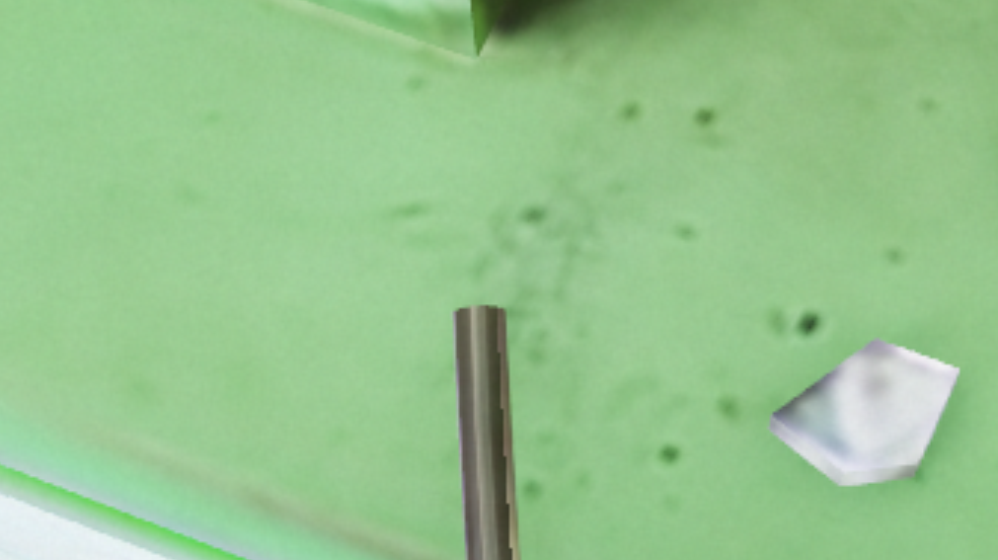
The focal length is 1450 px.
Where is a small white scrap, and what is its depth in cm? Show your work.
Location: (901, 404)
Endpoints: (829, 476), (888, 343)
Apparent size = √((888 − 829)² + (476 − 343)²) = 145 px
Actual size ≈ 1.8 cm
Distance from the camera = focal length × actual size ÷ apparent size = 1450 × 1.8 ÷ 145 = 18.0 cm
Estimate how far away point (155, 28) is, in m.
0.194
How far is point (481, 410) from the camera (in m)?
0.104
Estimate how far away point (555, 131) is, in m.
0.188
